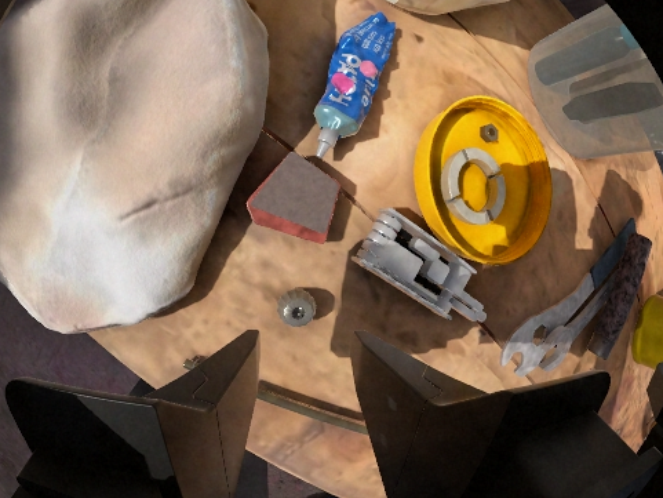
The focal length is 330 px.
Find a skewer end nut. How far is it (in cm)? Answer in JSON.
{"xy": [288, 305], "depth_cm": 14.8}
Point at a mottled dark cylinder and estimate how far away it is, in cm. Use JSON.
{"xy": [604, 330], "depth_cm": 16.4}
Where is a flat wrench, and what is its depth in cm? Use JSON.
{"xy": [518, 335], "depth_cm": 17.3}
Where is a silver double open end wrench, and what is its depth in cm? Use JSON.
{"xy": [564, 340], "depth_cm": 17.0}
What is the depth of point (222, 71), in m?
0.10
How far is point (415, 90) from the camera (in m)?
0.15
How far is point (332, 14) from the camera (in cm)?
14.2
